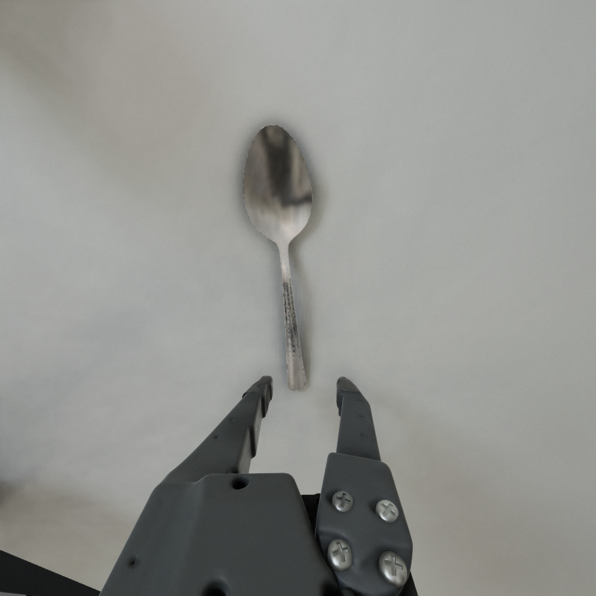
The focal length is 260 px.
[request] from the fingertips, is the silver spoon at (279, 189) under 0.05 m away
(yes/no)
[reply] No.
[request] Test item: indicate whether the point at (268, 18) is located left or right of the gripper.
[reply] Left.
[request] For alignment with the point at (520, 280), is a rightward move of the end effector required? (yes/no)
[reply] Yes.
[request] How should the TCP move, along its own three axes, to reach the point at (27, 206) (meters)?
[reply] Left by 0.132 m, up by 0.089 m, forward by 0.017 m.
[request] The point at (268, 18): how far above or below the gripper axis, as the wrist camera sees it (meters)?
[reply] Up by 0.160 m.
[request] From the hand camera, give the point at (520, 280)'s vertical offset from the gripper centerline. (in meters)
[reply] Up by 0.049 m.
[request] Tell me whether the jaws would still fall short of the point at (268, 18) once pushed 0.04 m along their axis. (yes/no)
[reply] No.
